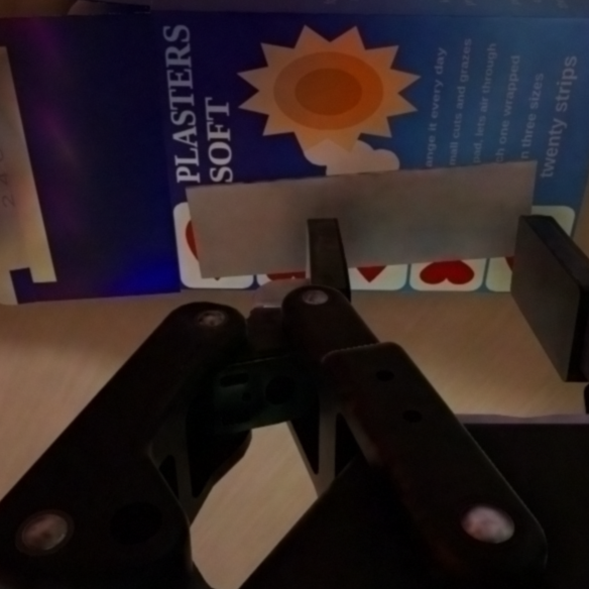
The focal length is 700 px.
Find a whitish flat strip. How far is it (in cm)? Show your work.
Pixel: (372, 224)
Endpoints: (193, 233), (531, 207)
Apparent size = √((531 − 193)² + (233 − 207)²) = 339 px
Actual size ≈ 8.4 cm
Distance = focal length × actual size ÷ apparent size = 700 × 8.4 ÷ 339 = 17.3 cm
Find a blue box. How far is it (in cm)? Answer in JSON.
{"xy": [431, 77], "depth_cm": 15.7}
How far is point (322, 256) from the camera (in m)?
0.15
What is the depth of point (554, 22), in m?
0.15
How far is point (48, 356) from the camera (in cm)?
24.9
